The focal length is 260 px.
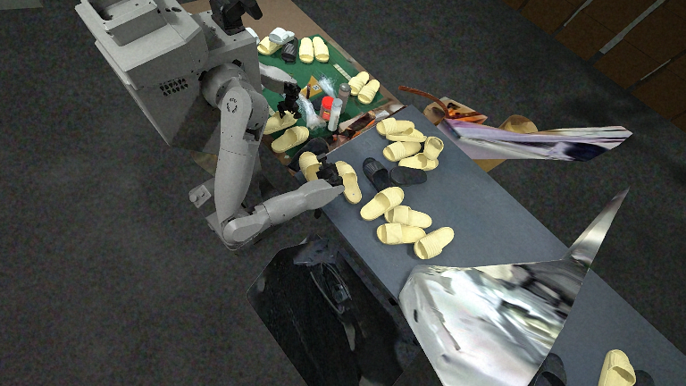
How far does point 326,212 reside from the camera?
129.0 cm

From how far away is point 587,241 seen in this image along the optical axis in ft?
4.756

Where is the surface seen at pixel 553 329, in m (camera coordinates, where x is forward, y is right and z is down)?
(1.160, 0.955, 0.619)

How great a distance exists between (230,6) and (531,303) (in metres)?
1.661

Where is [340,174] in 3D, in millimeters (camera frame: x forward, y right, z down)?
(1324, -12, -95)

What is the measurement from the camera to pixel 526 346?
1.109 m

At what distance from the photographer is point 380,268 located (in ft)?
3.996

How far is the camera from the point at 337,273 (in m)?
1.315

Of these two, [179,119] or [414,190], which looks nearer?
[179,119]

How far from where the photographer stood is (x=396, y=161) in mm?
1502

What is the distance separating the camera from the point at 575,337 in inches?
49.44

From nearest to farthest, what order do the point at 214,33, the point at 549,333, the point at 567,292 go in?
the point at 214,33
the point at 549,333
the point at 567,292

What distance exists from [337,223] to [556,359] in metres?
1.180

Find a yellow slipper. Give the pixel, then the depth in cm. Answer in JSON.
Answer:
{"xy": [278, 144], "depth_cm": 150.5}

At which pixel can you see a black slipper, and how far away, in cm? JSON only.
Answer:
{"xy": [374, 169], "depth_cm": 136.6}

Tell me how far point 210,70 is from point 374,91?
123.9 cm

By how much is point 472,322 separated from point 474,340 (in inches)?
2.83

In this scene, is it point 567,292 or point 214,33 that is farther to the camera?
point 567,292

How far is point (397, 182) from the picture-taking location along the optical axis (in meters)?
1.343
